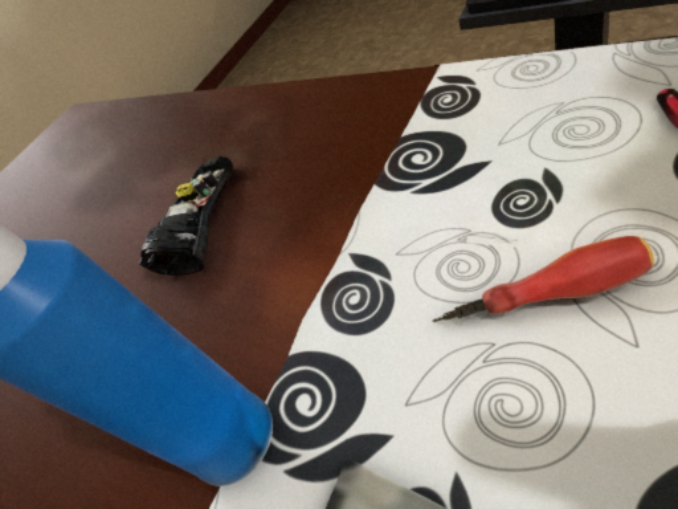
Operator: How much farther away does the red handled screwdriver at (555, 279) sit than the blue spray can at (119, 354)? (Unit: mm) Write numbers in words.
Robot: sixty-five millimetres
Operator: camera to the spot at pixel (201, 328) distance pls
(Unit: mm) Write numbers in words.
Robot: three hundred forty-three millimetres
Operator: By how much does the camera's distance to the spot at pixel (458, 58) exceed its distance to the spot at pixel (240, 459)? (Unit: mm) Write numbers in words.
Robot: one thousand six hundred seventy-five millimetres
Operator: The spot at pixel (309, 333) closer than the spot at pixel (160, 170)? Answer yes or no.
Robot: yes
